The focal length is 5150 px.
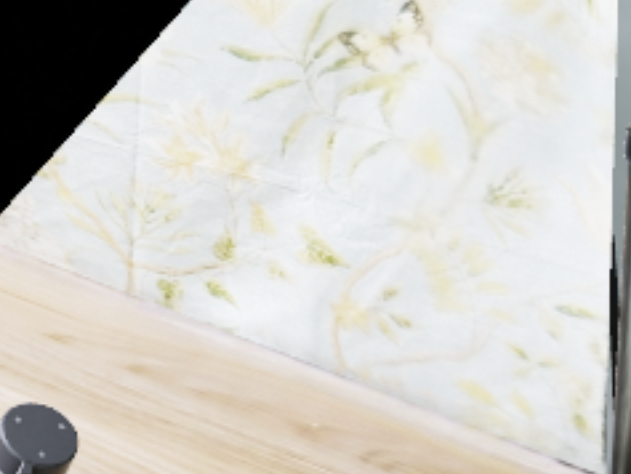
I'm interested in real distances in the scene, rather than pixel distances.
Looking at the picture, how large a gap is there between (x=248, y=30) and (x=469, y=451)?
426 mm

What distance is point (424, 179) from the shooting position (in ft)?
14.572

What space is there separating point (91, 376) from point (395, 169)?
342 millimetres

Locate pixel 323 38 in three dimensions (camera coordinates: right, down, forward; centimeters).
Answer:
(0.7, -16.9, 439.7)

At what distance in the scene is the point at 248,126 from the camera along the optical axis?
4476mm

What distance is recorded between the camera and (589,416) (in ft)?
14.854

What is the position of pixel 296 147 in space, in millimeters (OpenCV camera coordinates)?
(-16, -77, 4474)

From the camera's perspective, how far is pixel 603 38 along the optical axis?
4281 millimetres

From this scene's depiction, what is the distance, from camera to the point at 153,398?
14.914 ft

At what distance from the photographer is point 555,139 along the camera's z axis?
4.362 m

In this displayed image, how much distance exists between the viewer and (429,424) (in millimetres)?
4545

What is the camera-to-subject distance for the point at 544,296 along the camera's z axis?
4.459 meters

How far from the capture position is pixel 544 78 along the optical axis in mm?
4333

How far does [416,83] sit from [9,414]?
0.647 m

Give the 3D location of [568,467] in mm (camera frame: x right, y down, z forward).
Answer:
(221, 202, 4515)
